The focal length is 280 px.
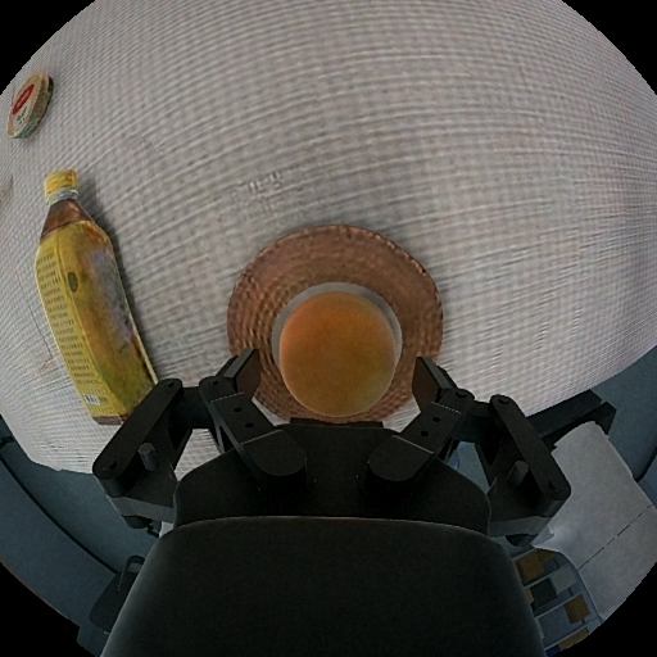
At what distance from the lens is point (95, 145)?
0.458 feet

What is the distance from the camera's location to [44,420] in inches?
9.87

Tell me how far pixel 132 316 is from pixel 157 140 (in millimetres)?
143

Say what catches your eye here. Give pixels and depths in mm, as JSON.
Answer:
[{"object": "drink bottle", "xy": [78, 258], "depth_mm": 130}, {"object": "orange jelly cup", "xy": [341, 372], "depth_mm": 143}]

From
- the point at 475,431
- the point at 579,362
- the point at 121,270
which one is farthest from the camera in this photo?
the point at 579,362

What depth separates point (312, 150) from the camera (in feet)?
0.504

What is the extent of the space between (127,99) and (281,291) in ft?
0.714

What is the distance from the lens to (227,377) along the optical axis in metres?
0.111

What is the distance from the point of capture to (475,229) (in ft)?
0.554

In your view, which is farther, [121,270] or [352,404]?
[121,270]

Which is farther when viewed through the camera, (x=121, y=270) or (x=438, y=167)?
(x=121, y=270)

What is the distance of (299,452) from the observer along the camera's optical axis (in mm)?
61

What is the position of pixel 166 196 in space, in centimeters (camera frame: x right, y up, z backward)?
(-11.7, 9.5, -16.1)

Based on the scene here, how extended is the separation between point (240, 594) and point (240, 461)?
0.172 feet

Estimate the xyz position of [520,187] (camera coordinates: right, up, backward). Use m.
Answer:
(0.145, 0.106, -0.156)

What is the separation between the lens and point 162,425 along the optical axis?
80mm

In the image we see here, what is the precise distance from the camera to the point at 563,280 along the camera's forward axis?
0.179 m

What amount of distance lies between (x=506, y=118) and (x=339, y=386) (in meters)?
0.230
